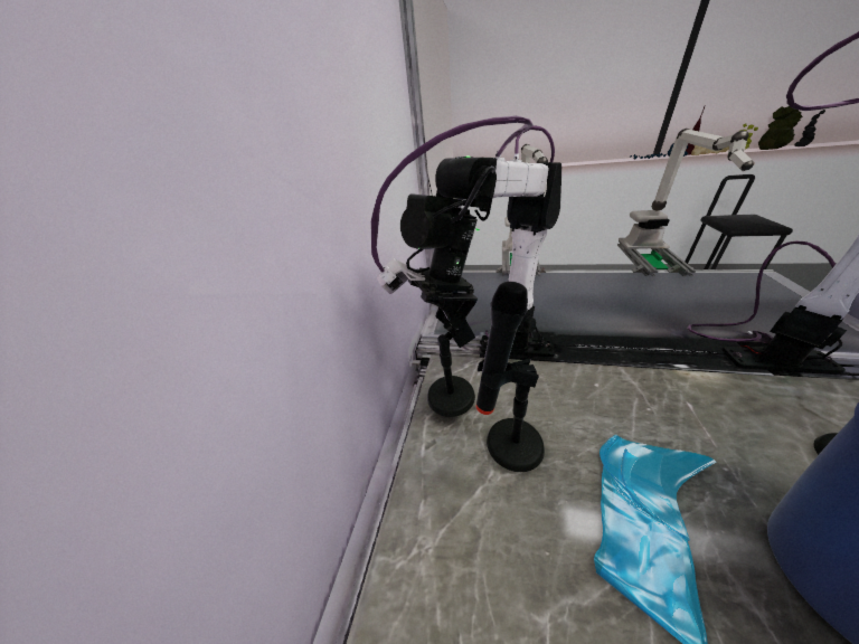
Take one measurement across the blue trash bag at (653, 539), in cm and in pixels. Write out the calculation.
Actual size ≈ 26.8 cm
Edges: (650, 616), (658, 447)
Size in the image = √((658 - 650)² + (616 - 447)²) = 169 px
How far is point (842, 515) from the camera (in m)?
0.312
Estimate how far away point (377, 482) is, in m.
0.581
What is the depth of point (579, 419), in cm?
61.5
